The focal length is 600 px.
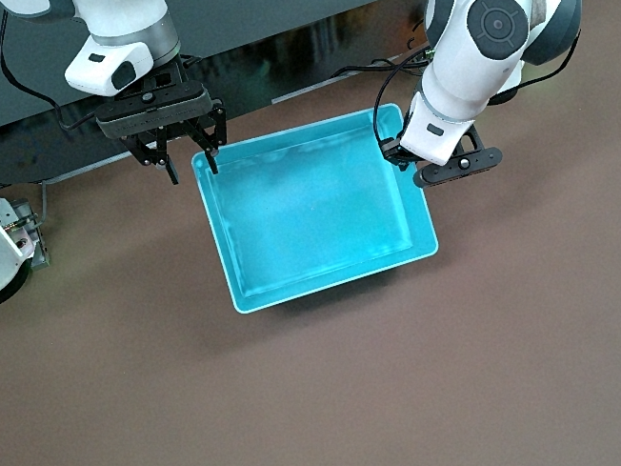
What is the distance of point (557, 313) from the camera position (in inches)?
37.22

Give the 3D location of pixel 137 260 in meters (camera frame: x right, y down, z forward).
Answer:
(-0.306, 0.049, 1.100)

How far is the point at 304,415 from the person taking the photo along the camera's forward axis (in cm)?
89.2

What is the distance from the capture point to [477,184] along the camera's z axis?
1.129m

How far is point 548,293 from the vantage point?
969 millimetres

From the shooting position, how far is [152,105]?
0.661m

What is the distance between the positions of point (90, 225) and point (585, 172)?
0.949 meters

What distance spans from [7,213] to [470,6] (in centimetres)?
90.6

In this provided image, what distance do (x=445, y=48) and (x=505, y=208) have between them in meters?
0.515

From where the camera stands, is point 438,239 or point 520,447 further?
point 438,239

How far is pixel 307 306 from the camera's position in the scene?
3.296 ft

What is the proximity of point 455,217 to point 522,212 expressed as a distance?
0.408ft

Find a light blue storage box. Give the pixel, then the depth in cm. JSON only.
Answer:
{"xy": [336, 222], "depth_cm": 99.1}

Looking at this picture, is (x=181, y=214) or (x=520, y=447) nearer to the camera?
(x=520, y=447)

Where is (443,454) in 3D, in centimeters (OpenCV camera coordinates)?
(18.8, 31.3, 83.3)

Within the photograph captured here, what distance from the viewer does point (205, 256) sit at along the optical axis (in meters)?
1.090

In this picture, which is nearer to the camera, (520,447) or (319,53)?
(520,447)

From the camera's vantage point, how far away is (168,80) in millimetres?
711
